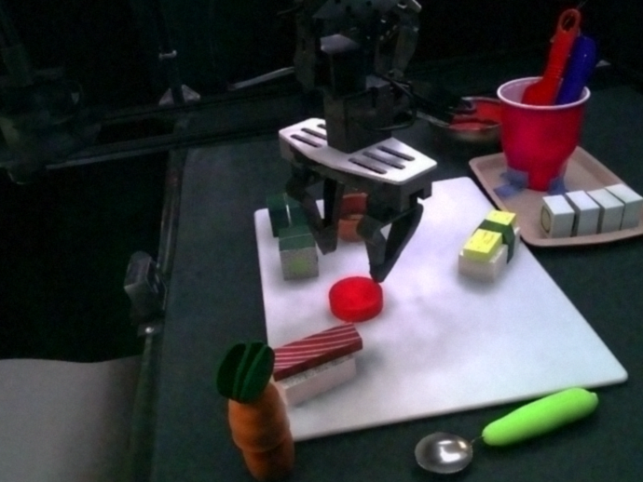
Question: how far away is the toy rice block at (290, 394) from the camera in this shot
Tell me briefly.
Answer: 0.465 m.

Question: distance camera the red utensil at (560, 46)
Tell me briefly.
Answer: Estimated at 0.687 m.

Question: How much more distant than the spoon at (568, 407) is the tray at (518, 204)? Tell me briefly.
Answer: 0.272 m farther.

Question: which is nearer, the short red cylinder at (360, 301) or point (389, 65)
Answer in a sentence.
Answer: That would be the short red cylinder at (360, 301).

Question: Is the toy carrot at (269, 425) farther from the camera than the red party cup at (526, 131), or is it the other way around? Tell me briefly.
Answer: The red party cup.

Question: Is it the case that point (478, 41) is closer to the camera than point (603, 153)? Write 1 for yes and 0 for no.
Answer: 0

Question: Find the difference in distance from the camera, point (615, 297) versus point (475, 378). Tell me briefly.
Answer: Around 0.073 m deeper.

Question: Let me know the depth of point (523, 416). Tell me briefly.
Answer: Estimated at 0.426 m.

